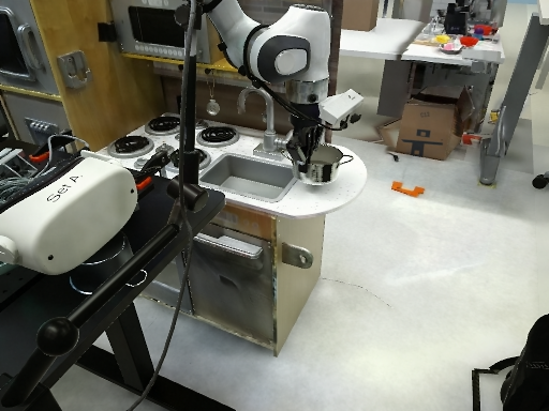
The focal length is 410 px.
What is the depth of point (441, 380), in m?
1.214
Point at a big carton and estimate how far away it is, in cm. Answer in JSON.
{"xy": [440, 120], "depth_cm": 218.0}
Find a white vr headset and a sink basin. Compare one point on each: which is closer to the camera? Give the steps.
White vr headset: pixel (68, 204), depth ≈ 48.1 cm
Sink basin: pixel (278, 178), depth ≈ 115.2 cm
Comparison: 48.1 < 115.2
Closer to the camera: white vr headset
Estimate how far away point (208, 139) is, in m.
1.236
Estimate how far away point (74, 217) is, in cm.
49.3
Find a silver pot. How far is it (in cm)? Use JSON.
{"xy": [327, 167], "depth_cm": 95.8}
